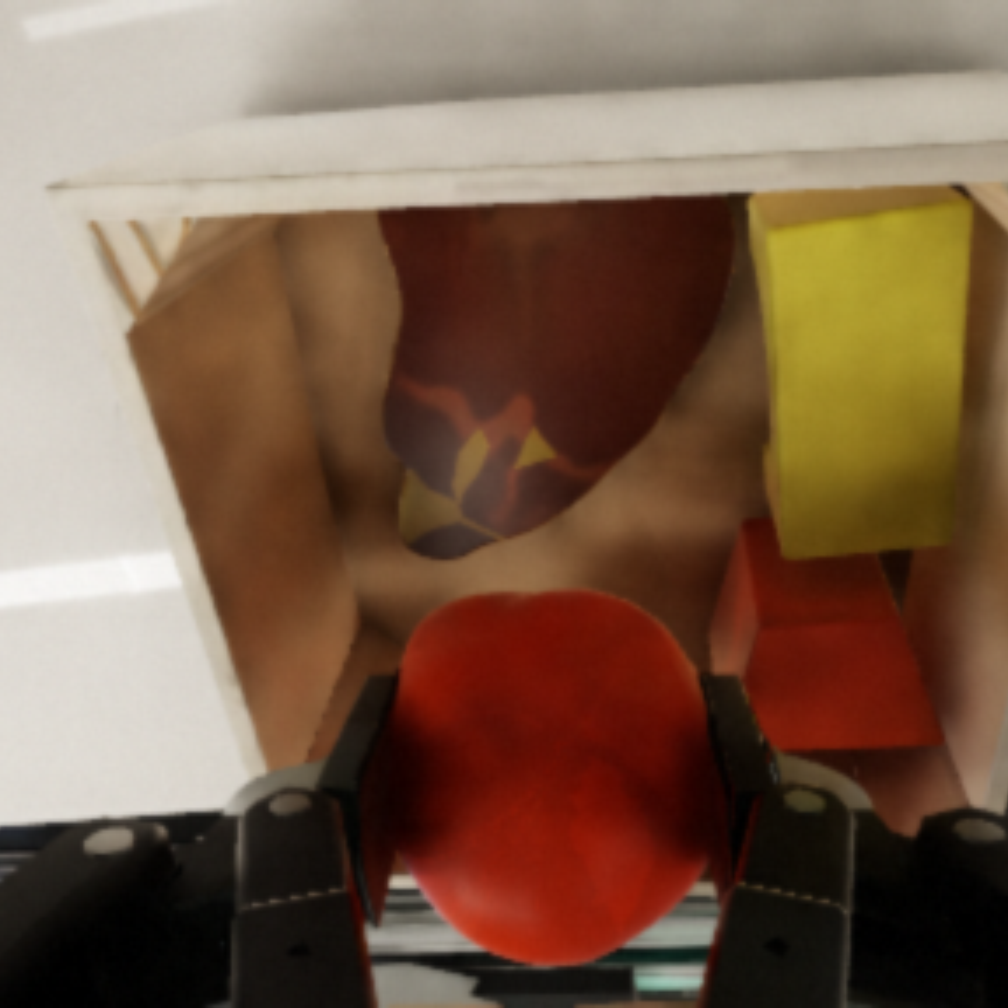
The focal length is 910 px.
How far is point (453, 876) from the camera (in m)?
0.128
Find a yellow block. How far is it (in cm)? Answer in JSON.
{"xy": [831, 302], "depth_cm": 14.0}
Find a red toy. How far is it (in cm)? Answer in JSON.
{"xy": [551, 862], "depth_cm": 12.5}
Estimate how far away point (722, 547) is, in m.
0.197
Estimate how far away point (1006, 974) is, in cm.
10.5
